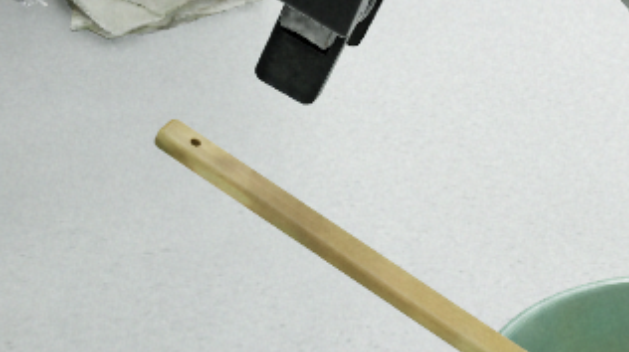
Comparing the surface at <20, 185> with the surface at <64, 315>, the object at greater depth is the surface at <20, 185>.
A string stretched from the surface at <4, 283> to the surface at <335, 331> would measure 6.7 in.
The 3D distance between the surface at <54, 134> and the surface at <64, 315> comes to 7.4 in.
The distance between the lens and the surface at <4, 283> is 26.0 in.
